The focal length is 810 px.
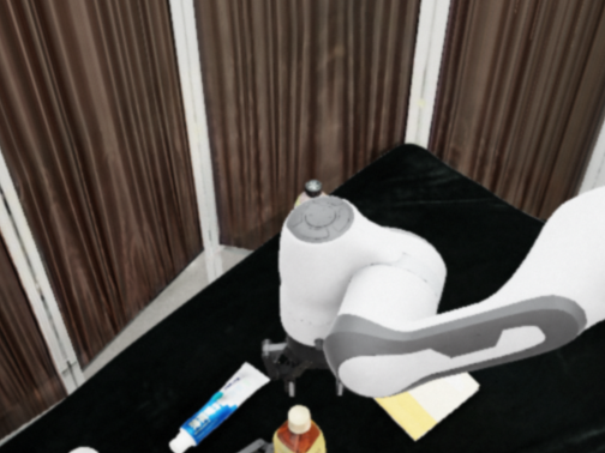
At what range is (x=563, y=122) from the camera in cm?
182.9

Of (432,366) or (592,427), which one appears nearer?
(432,366)

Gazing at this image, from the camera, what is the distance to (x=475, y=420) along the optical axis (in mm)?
1320

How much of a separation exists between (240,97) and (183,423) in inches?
30.90

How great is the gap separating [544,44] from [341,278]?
1021mm

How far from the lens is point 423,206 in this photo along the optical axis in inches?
64.44

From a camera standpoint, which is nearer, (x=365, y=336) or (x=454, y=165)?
(x=365, y=336)

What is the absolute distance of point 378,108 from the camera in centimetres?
175.4

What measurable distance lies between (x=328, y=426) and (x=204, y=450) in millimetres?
201

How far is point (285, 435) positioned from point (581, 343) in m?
0.600

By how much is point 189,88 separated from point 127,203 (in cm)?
29.0

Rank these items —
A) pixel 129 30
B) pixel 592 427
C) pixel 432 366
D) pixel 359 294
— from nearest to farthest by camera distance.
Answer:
pixel 432 366 → pixel 359 294 → pixel 592 427 → pixel 129 30

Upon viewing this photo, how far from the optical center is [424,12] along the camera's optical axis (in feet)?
5.072

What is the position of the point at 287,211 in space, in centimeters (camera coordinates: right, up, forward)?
(-3.8, 3.9, 206.4)

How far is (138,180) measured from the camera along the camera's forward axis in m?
1.797

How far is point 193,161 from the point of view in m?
1.952

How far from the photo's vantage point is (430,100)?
1.706 meters

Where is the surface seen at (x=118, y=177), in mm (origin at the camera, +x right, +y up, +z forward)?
(-394, 104, 1725)

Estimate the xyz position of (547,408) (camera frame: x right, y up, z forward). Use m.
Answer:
(0.405, -0.300, 1.334)

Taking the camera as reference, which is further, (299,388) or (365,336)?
(299,388)

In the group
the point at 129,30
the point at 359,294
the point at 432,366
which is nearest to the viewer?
the point at 432,366

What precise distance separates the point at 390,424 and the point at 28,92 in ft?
2.736

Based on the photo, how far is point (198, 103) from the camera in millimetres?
1832
